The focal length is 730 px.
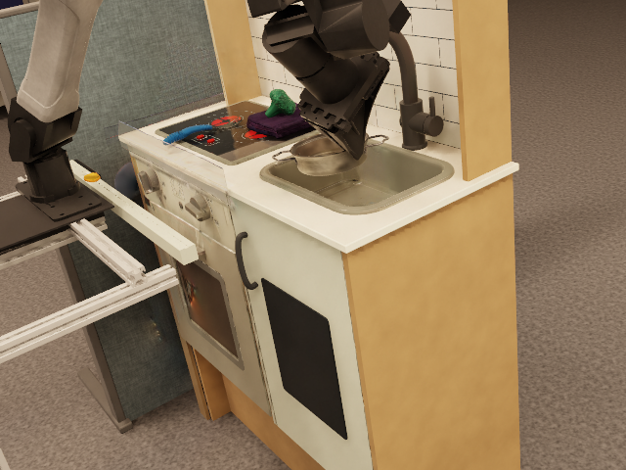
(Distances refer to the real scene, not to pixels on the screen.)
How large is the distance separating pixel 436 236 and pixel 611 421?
734 mm

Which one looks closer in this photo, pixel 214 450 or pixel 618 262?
pixel 214 450

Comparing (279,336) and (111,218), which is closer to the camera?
(279,336)

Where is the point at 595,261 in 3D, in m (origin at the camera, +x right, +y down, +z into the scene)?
(0.734, 0.070, 1.891)

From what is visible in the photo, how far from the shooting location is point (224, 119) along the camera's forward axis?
1.269 meters

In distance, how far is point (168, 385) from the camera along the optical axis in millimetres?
1611

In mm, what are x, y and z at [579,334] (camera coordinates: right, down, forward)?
(598, 223, 1631)

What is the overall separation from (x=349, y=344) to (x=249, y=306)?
265mm

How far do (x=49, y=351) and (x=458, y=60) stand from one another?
4.769ft

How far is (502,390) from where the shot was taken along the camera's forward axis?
3.504 ft

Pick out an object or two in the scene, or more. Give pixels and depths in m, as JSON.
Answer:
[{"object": "green broccoli", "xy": [289, 107], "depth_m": 1.156}, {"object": "tap lever", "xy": [431, 126], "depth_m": 0.973}, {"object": "blue handled utensil", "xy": [175, 137], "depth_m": 1.186}, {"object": "round metal container", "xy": [321, 161], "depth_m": 0.877}, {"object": "oven knob", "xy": [153, 186], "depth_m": 1.229}]

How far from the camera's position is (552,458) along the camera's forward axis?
1.319 metres

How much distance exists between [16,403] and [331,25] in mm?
1377

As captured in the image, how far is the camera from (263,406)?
3.989 ft

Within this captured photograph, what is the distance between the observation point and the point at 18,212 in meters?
1.009

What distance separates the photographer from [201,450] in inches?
58.01

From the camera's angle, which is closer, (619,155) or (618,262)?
(618,262)

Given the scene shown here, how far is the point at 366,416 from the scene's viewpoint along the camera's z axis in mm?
921
